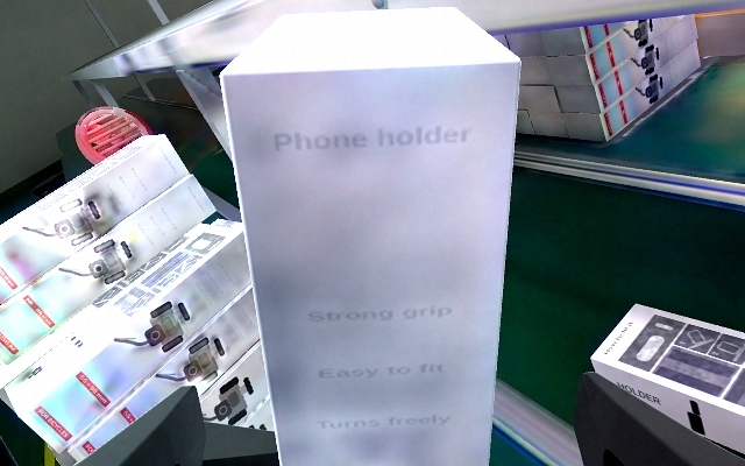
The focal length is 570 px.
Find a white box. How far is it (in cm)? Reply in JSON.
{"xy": [366, 380], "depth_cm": 10.2}
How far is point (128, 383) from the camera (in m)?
0.416
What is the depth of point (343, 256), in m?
0.090
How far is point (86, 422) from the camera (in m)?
0.399
